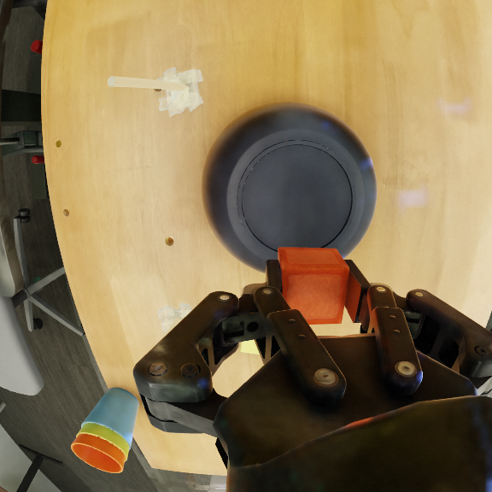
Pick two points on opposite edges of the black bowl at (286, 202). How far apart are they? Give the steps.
Physical size ~ 14.1 cm
Edges: (202, 201), (374, 167)
Size in the image = sqrt((374 - 202)**2 + (201 - 167)**2) = 175 px
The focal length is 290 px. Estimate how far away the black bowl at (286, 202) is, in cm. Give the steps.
Distance = focal length * physical size / size in the image = 290 * 14.1 / 175 = 23.4 cm
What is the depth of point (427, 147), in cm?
25.3
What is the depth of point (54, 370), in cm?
137.8
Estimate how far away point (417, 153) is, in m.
0.256
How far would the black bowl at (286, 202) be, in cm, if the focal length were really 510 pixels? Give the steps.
Distance = focal length * physical size / size in the image = 510 * 14.1 / 175 = 41.1 cm
